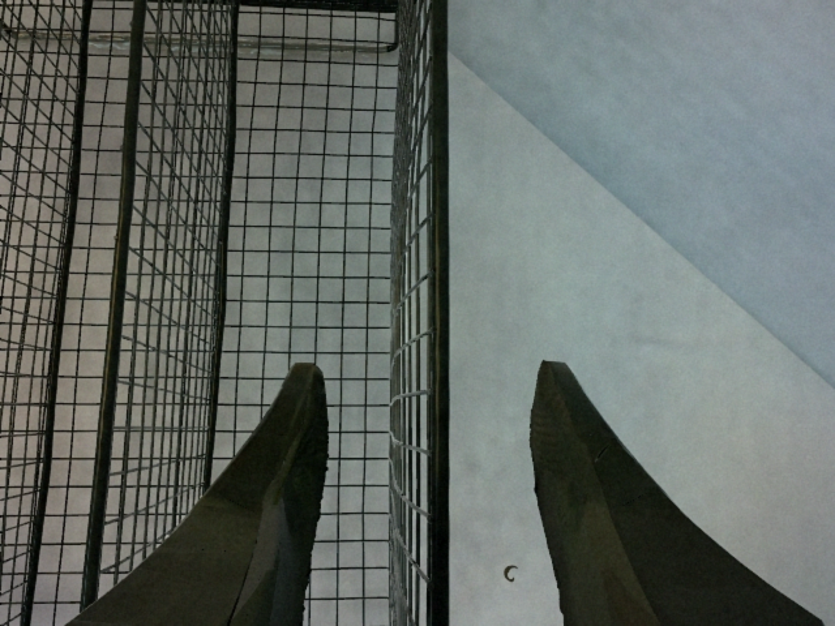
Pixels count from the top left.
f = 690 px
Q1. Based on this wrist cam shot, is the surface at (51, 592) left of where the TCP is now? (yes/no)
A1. yes

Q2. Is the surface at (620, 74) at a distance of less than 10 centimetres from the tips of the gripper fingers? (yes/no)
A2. no

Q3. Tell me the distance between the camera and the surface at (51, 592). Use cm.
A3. around 35.2 centimetres

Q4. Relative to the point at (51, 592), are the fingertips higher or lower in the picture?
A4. higher

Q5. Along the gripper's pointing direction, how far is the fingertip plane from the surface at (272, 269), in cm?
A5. around 21.6 centimetres

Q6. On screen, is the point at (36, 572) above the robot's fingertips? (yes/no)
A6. no

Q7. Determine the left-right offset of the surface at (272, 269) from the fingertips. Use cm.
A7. left 8.4 centimetres

